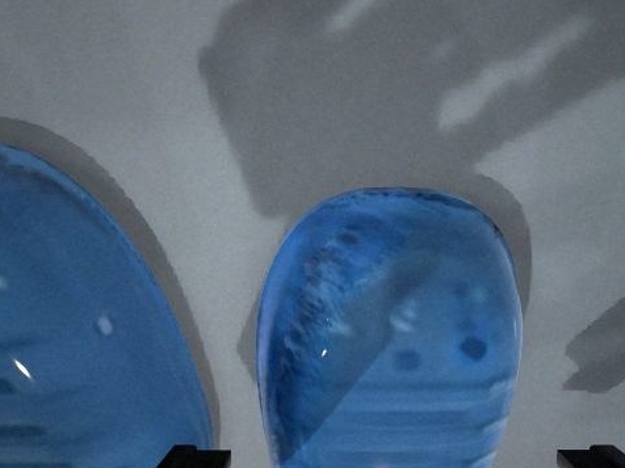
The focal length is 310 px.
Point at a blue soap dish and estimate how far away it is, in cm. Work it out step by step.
Location: (377, 400)
Opposite edges: (257, 376), (517, 376)
Apparent span = 517 - 257 = 260 px
Real span: about 4.8 cm
Depth = focal length * real span / apparent span = 310 * 4.8 / 260 = 5.7 cm
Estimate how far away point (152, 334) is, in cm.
6.5
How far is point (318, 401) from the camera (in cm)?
5.3
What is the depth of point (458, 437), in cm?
5.7
